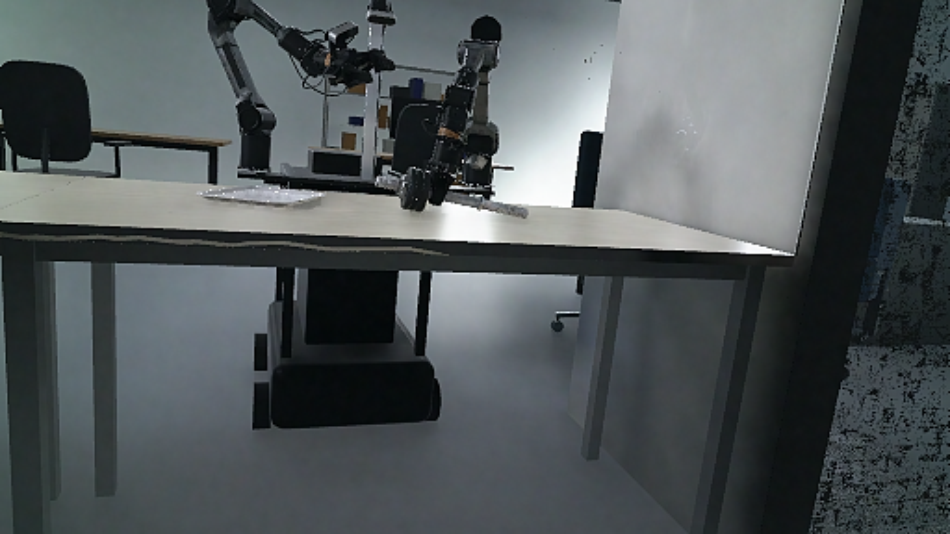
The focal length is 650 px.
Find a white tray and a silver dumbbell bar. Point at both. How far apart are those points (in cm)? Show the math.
White tray: at (229, 191), depth ≈ 142.4 cm
Silver dumbbell bar: at (453, 199), depth ≈ 143.9 cm
Offset in the image plane ≈ 49.0 cm
Depth offset = 143.9 - 142.4 = 1.5 cm
Distance = √(offset in the image plane² + depth offset²) = √(49.0² + 1.5²) = 49.0 cm
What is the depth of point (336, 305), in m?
2.01
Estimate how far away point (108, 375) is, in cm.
150.5
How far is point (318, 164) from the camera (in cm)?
213.9
